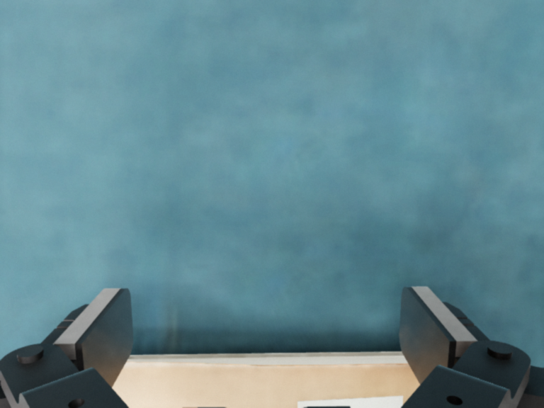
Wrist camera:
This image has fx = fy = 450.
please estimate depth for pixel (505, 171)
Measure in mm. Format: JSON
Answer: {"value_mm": 160}
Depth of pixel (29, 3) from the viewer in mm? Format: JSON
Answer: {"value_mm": 148}
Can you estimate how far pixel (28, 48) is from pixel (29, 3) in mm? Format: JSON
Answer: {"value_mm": 14}
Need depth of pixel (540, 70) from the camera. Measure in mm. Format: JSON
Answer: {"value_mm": 153}
